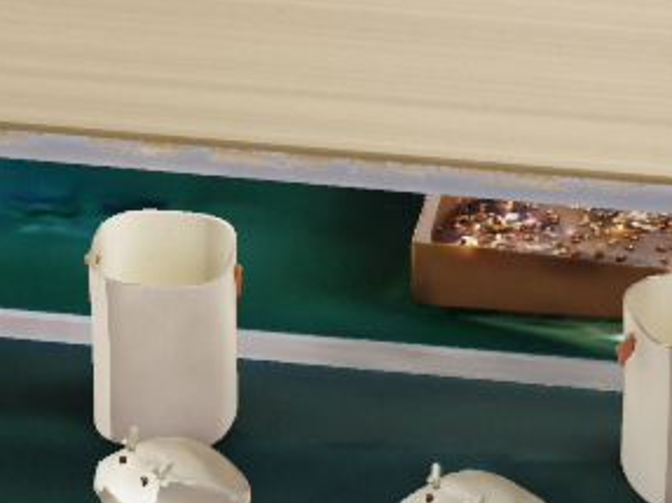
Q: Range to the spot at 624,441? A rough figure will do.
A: 15 feet.
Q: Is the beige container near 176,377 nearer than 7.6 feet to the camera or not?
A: No.
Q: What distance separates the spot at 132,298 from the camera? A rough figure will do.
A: 14 feet.
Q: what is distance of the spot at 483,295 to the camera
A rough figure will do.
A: 15 feet.
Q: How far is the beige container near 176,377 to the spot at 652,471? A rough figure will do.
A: 1 foot.
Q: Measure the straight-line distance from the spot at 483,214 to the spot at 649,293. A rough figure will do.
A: 1 foot.
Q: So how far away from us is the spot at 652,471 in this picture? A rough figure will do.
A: 14 feet.
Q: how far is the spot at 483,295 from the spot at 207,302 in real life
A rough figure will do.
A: 1 foot.
